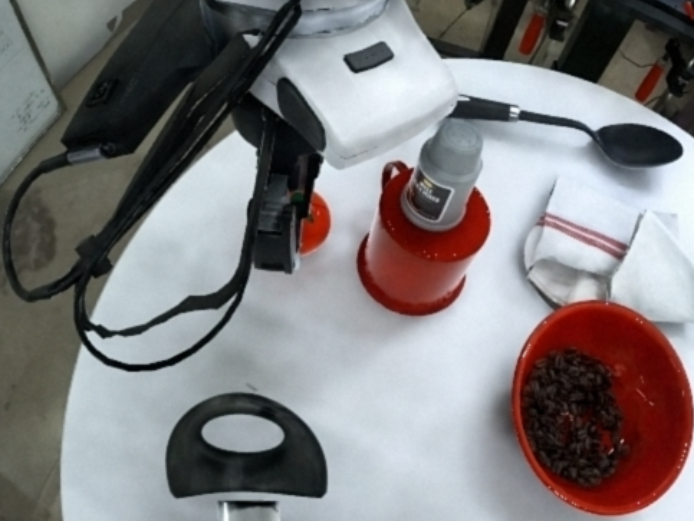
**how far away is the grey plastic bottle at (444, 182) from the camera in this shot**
10.6 inches.

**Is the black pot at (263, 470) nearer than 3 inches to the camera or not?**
No.

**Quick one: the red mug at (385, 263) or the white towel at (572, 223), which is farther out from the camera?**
The white towel.

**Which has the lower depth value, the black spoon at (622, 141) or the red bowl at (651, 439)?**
The red bowl.

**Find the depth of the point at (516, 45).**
69.0 inches.

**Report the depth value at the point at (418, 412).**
13.2 inches.

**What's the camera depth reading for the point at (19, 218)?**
46.3 inches.

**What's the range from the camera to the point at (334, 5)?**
6.4 inches.

